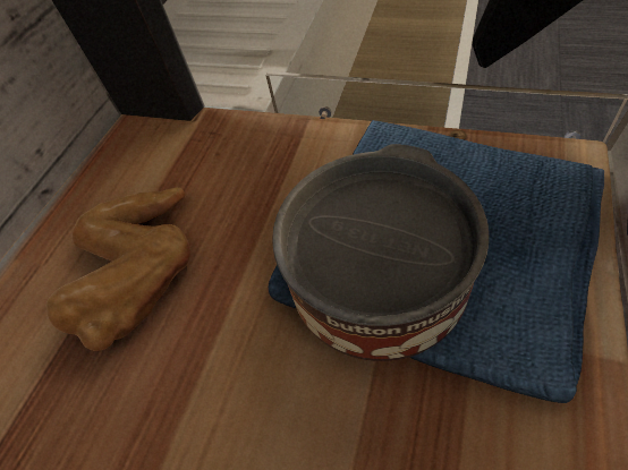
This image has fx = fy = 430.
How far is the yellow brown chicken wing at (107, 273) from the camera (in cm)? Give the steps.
Physical size ≈ 7.2 cm
Opposite edges: (63, 332), (173, 188)
Size in the image = √((173 - 63)² + (332 - 188)²) = 181 px
Distance = focal length × physical size / size in the image = 430 × 7.2 / 181 = 17.1 cm
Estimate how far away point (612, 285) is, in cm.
15.6
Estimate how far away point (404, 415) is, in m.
0.14
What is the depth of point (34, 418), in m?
0.15
